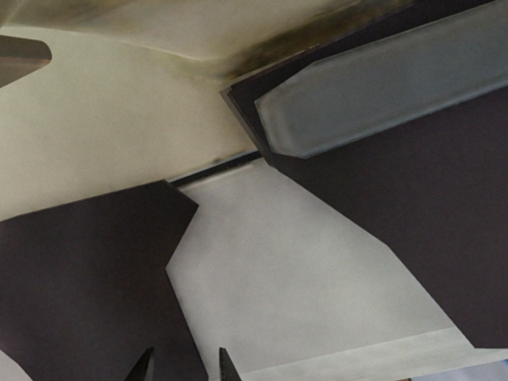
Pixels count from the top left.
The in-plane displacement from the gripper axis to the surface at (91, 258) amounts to 3.8 centimetres left and 3.0 centimetres up.
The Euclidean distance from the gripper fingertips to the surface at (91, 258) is 5.2 centimetres.
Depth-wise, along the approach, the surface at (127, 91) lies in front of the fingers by 2.2 centimetres.
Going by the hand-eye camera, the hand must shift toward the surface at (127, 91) up.
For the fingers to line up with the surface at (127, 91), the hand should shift 2.1 centimetres left.
